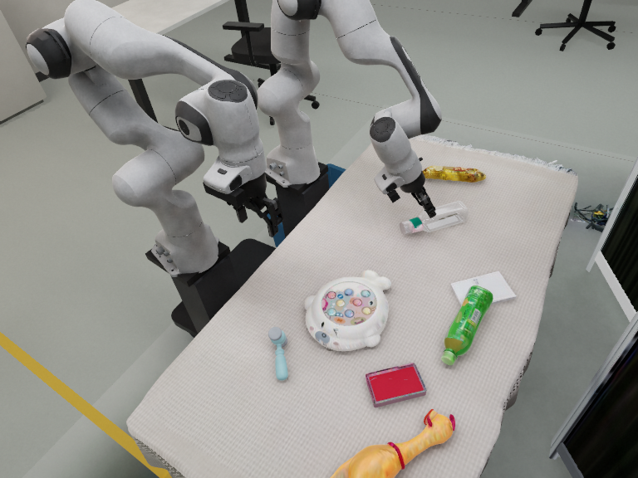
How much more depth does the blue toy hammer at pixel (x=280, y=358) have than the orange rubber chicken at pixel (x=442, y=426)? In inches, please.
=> Relative to the orange rubber chicken at pixel (x=442, y=426), the blue toy hammer at pixel (x=280, y=358) is further back by 6.2 in.
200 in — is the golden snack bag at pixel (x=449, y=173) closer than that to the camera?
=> Yes
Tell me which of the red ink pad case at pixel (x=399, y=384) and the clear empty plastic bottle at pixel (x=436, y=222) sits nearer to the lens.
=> Weighing the red ink pad case at pixel (x=399, y=384) against the clear empty plastic bottle at pixel (x=436, y=222) for camera distance, the nearer is the red ink pad case.
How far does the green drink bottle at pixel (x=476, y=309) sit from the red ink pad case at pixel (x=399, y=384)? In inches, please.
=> The distance from the red ink pad case at pixel (x=399, y=384) to the green drink bottle at pixel (x=476, y=309) is 10.5 in.
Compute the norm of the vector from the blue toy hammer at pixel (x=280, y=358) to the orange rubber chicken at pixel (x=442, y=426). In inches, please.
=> Measured point to point, the blue toy hammer at pixel (x=280, y=358) and the orange rubber chicken at pixel (x=442, y=426) are 15.6 in apart.
